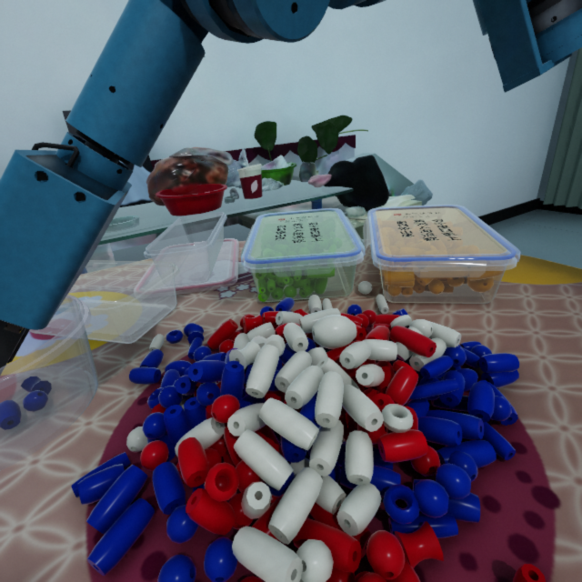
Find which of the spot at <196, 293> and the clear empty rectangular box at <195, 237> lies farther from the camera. The clear empty rectangular box at <195, 237>.
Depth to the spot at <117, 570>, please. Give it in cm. 16.4 cm.
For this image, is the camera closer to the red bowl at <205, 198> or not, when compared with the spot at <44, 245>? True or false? False.
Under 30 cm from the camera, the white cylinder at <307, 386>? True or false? True.
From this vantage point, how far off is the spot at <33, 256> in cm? 16.8 cm.
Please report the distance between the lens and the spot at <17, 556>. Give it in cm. 17.4 cm.
